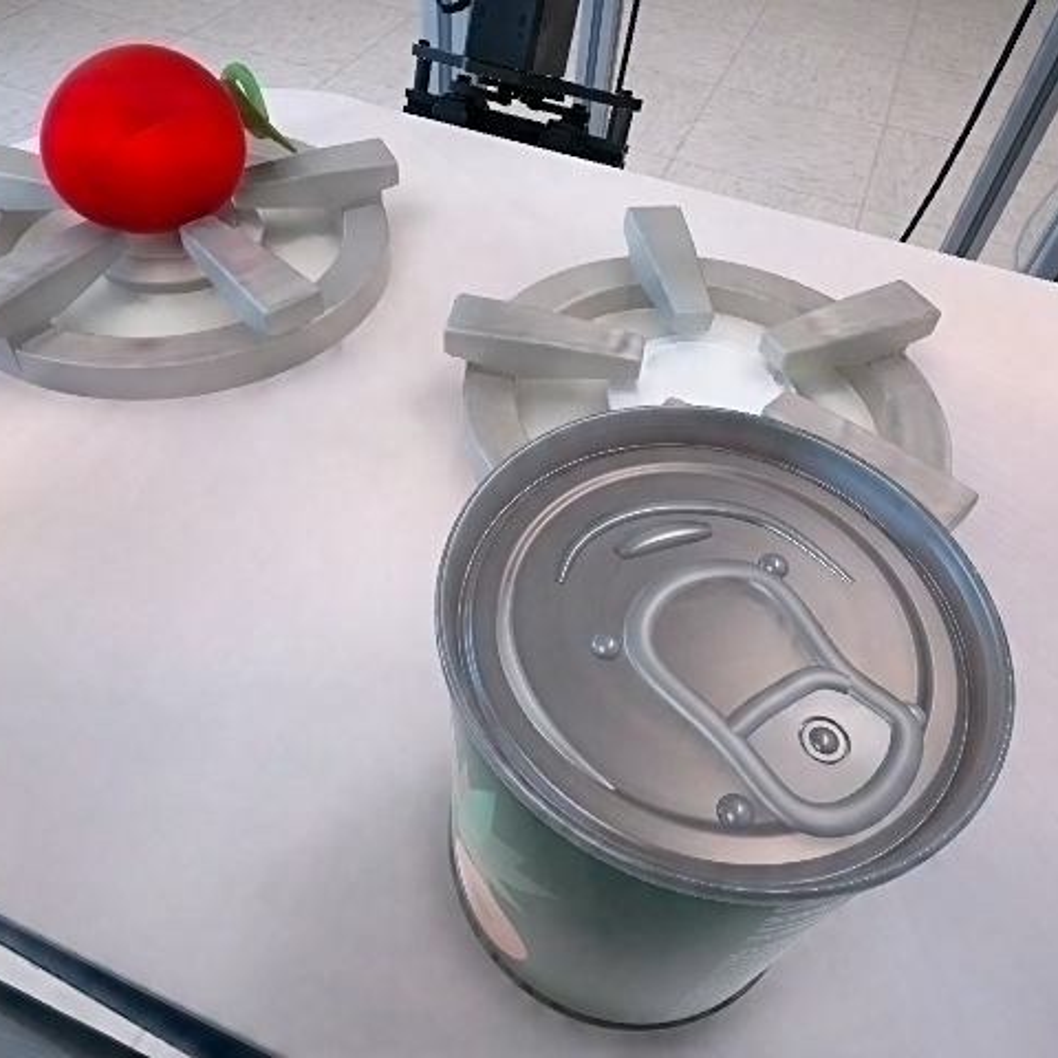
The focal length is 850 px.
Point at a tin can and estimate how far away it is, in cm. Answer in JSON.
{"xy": [640, 862], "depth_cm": 8.1}
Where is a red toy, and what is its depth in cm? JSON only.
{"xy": [106, 155], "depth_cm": 21.7}
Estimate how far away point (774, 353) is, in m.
0.23
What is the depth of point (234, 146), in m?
0.24
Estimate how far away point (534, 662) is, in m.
0.10
